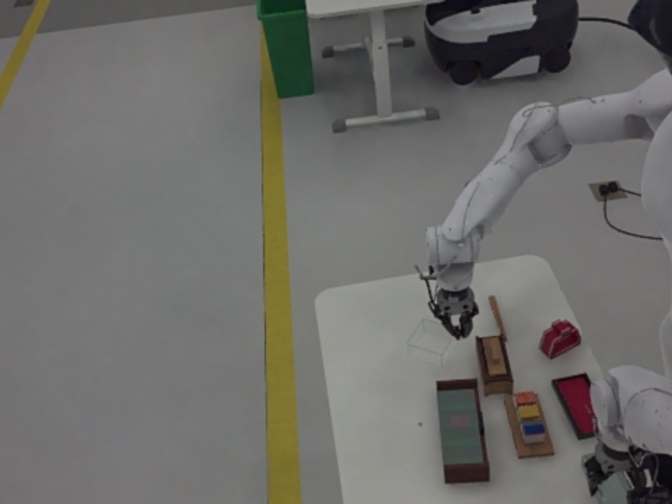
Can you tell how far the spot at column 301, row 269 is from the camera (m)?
3.26

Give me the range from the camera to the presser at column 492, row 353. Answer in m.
1.82

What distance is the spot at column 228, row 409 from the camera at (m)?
2.76

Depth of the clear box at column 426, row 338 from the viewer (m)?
1.97

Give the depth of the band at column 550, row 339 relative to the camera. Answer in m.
1.86

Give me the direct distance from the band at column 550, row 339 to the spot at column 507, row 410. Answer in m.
0.20

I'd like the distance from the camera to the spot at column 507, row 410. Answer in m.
1.77

